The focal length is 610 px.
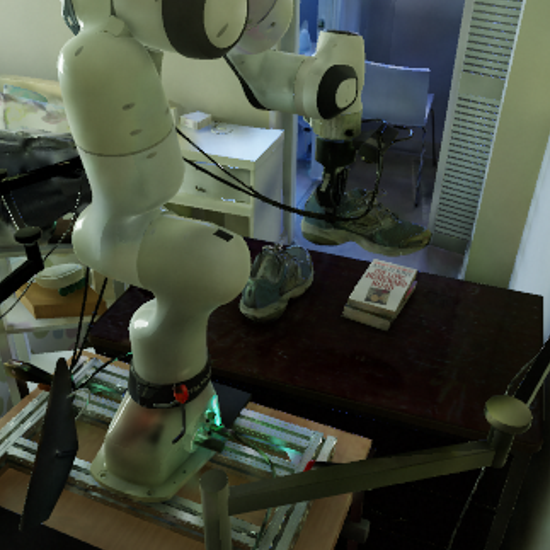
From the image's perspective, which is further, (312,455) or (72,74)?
(312,455)

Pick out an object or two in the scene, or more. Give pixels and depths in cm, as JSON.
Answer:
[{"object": "white paperback book", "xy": [383, 285], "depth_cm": 133.8}, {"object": "blue grey trainer", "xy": [394, 232], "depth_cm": 118.0}]

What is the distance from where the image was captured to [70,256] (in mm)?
2254

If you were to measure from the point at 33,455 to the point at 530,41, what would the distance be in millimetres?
2015

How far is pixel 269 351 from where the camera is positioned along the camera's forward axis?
122.2cm

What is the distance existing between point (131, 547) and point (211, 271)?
42.8 centimetres

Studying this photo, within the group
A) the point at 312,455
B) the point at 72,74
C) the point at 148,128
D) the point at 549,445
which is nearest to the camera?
the point at 72,74

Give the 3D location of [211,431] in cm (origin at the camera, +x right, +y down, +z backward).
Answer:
(-9.5, 24.4, -95.8)

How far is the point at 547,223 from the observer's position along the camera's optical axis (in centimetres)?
180.8

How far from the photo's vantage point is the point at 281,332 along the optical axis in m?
1.271

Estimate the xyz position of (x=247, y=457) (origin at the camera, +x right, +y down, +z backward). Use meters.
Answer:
(-0.041, 0.293, -0.988)

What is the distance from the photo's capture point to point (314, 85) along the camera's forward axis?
950 mm

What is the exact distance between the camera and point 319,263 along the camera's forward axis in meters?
1.497

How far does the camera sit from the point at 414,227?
1.192 metres

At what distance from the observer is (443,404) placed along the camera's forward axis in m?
1.099

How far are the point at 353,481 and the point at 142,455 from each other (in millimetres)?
430

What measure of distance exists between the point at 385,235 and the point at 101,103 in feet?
2.256
